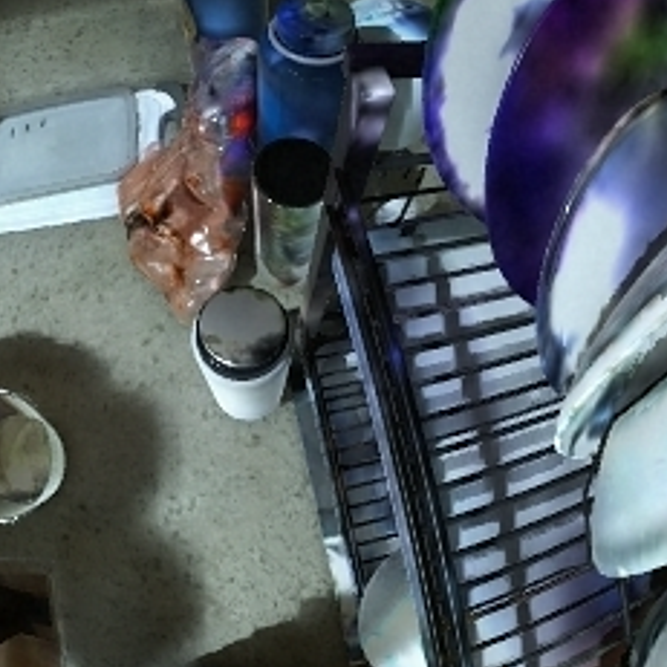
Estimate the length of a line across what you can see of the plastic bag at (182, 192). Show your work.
Actual size ≈ 28.6 cm
Edge pixels: (166, 299), (206, 38)
Size in the image = √((206 - 166)² + (299 - 38)²) = 264 px
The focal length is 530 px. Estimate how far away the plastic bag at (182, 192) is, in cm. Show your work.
Depth = focal length × actual size / size in the image = 530 × 28.6 / 264 = 57.4 cm
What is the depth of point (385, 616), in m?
0.353
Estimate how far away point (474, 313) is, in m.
0.293
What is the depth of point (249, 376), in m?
0.346
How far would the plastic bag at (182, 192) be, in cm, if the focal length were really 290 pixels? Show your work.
Depth = focal length × actual size / size in the image = 290 × 28.6 / 264 = 31.4 cm
